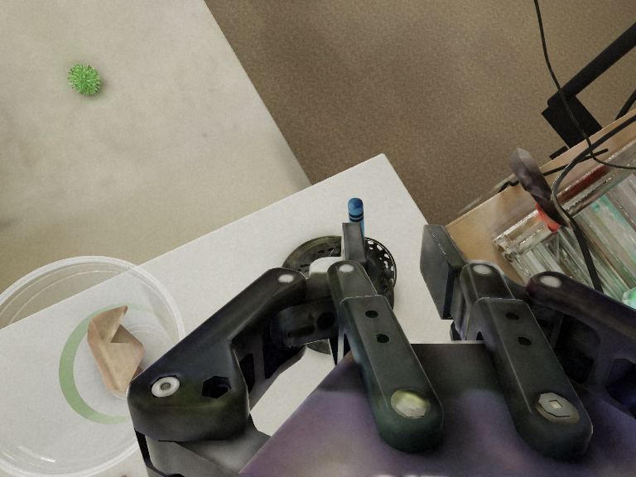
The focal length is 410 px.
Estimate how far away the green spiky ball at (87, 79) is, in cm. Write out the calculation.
Actual size ≈ 3.5 cm
Edge pixels: (73, 79), (100, 79)
Size in the image = 100 − 73 = 27 px
Depth = focal length × actual size / size in the image = 410 × 3.5 / 27 = 53.1 cm
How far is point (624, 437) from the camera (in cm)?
7.4
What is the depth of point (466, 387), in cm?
8.4
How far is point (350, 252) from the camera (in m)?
0.141
